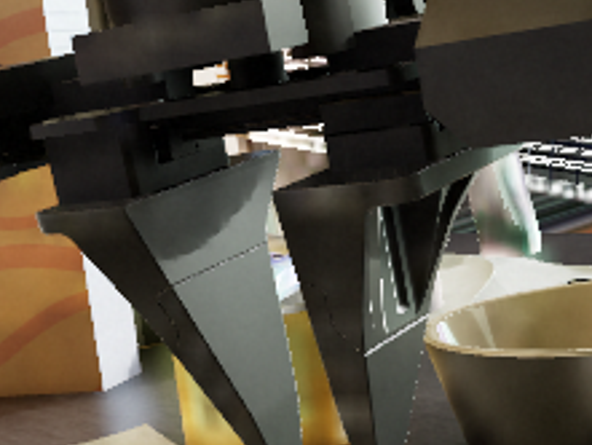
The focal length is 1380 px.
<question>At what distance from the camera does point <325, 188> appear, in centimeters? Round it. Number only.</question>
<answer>26</answer>
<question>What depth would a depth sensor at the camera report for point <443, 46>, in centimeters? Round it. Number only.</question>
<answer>24</answer>
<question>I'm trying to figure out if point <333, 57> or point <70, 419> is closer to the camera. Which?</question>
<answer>point <333, 57></answer>
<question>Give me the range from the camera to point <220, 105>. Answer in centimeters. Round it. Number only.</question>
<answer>28</answer>
